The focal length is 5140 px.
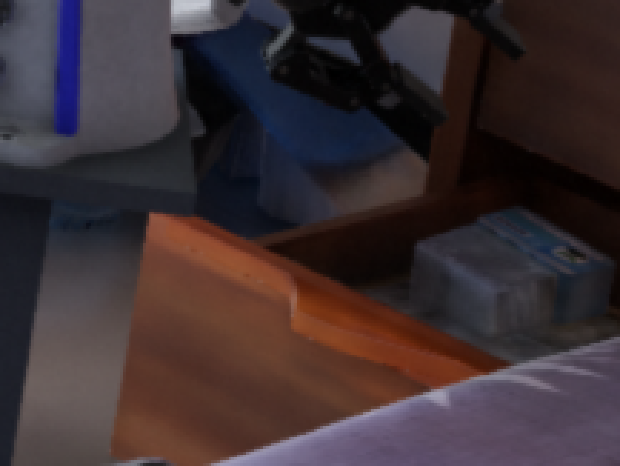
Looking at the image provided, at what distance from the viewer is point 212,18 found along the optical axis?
2.659 m

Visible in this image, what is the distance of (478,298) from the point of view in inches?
119.42

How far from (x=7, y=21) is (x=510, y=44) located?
0.530 metres

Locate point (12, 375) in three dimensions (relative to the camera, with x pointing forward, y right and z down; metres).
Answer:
(2.394, -0.139, 0.067)

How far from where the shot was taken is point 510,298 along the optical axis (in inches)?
119.30

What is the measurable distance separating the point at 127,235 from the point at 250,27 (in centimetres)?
17.0

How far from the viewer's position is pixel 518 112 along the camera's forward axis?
312.2 centimetres

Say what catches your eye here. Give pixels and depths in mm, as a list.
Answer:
- translucent wrapped box [478, 275]: 3036 mm

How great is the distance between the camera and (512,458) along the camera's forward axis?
213.4 cm

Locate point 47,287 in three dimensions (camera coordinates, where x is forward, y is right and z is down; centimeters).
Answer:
(345.2, -17.7, 3.6)

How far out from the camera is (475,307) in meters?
3.036

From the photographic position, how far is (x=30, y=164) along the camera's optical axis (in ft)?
7.601

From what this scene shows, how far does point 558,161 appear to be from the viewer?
3.108 metres
